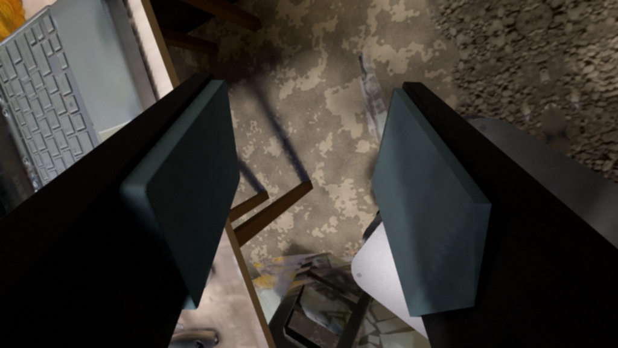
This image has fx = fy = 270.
| fingertips nearer the spot at (119, 26) or the grey laptop keyboard at pixel (29, 62) | The spot at (119, 26). |
| remaining stroke from the fingertips to the spot at (27, 131) | 0.176 m. |
| required lateral move for the spot at (27, 131) | Left. |
